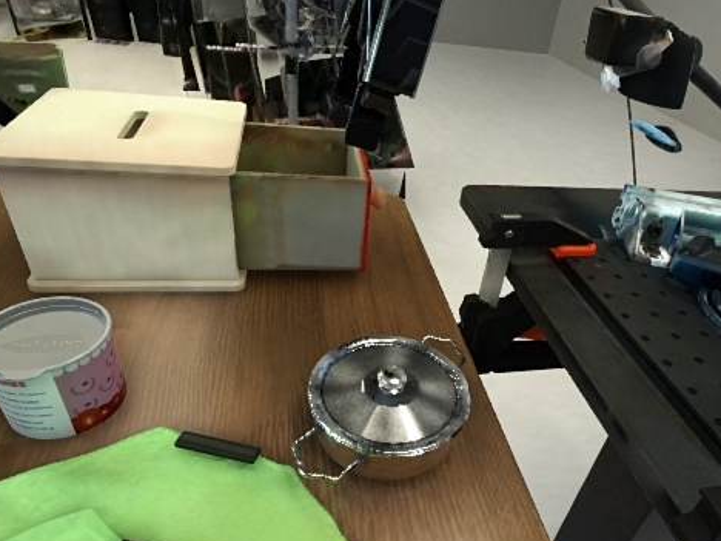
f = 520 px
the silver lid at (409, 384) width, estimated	3.8 inches
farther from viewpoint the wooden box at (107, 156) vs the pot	the wooden box
